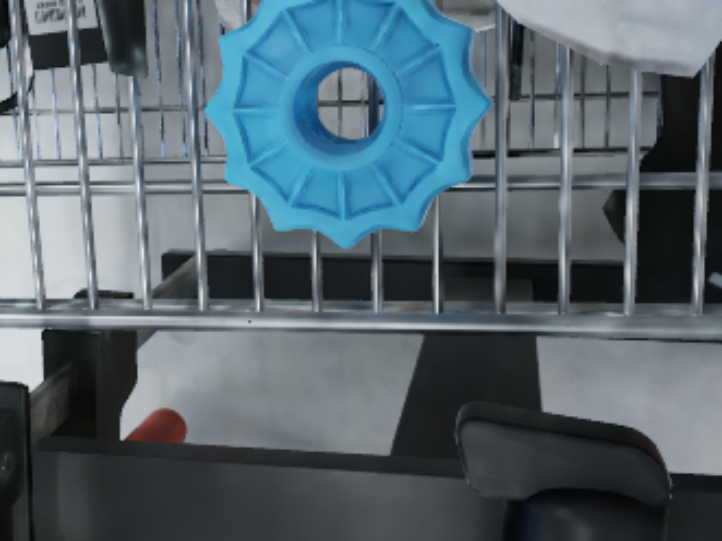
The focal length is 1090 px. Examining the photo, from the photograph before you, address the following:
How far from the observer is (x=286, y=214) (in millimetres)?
324

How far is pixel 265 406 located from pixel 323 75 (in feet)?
2.70

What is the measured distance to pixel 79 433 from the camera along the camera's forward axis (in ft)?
1.25

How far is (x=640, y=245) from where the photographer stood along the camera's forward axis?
25.62 inches

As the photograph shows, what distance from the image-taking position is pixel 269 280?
1016 millimetres

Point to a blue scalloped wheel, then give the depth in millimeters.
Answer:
(315, 29), 312 millimeters

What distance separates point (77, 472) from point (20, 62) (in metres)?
0.14

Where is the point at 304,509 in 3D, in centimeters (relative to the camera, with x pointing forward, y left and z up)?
(33.9, 1.8, -7.5)

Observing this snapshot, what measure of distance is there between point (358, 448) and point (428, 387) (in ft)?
1.49

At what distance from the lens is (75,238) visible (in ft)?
3.64

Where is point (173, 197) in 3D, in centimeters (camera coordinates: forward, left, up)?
(108.7, 18.9, 7.4)

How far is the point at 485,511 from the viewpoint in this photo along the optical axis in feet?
1.09

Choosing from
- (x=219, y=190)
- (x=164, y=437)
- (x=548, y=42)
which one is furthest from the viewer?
(x=548, y=42)

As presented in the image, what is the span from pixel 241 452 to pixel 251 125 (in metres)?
0.10

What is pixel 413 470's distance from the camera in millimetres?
335

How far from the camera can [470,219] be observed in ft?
3.45

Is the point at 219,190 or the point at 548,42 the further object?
the point at 548,42
